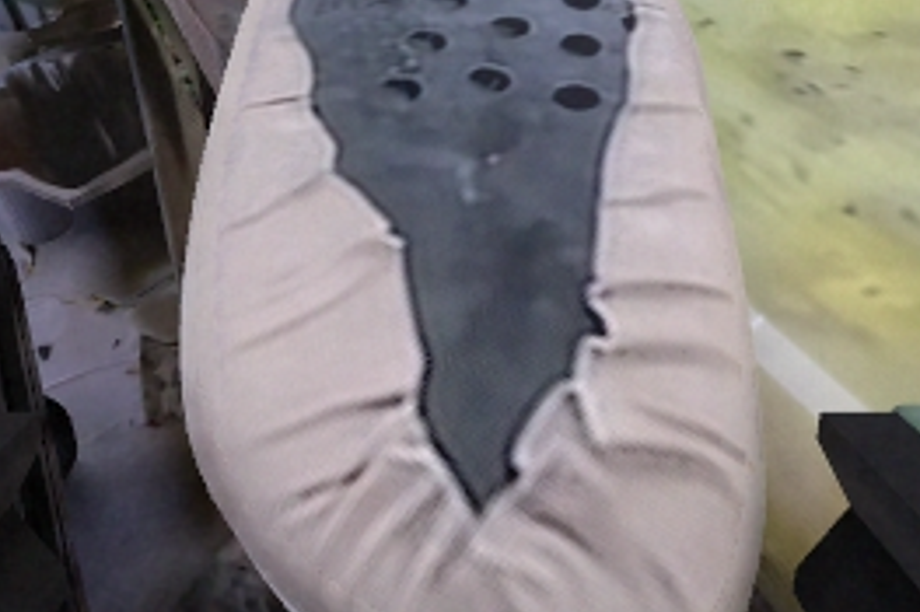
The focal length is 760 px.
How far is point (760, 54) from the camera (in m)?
0.175
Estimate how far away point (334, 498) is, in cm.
7.8
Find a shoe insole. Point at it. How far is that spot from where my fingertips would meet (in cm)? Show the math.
Where the fingertips would meet: pixel (432, 435), depth ~ 9.1 cm
Shoe insole: pixel (376, 278), depth ~ 9.8 cm
Forward = object depth - fingertip depth = 9.8 - 9.1 = 0.7 cm
Right of the fingertips ~ -0.7 cm
Down from the fingertips ~ -1.8 cm
Straight-line distance = sqrt(forward**2 + right**2 + down**2) = sqrt(0.7**2 + (-0.7)**2 + (-1.8)**2) = 2.1 cm
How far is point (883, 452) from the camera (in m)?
0.067
